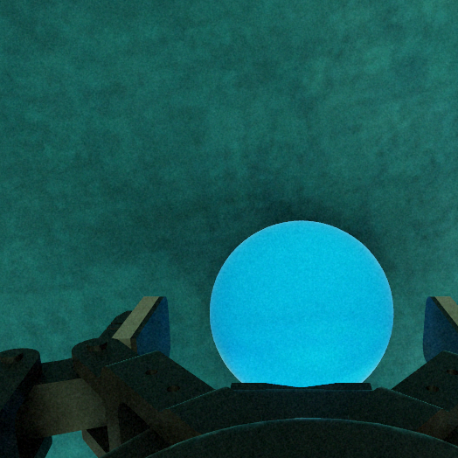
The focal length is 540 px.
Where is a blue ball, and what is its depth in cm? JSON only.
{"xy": [295, 308], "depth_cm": 15.3}
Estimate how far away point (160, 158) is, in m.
0.199
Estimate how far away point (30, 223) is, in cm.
20.6
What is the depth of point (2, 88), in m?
0.192
